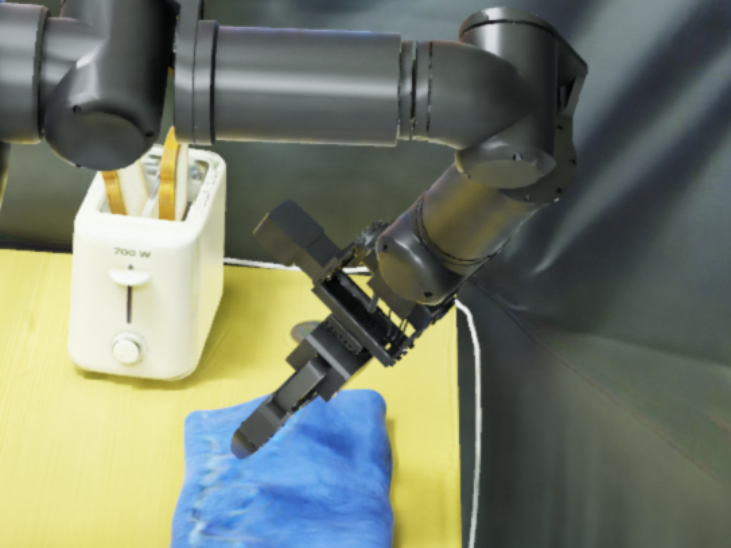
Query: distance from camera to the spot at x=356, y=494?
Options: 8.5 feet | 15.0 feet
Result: 8.5 feet
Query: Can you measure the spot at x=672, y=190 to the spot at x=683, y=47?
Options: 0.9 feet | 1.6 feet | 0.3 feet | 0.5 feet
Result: 0.5 feet
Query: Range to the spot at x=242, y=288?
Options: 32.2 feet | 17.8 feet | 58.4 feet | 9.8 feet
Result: 9.8 feet
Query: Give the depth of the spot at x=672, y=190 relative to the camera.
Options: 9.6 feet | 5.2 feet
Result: 9.6 feet
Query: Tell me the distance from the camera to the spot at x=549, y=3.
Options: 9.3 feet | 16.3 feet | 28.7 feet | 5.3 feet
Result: 9.3 feet
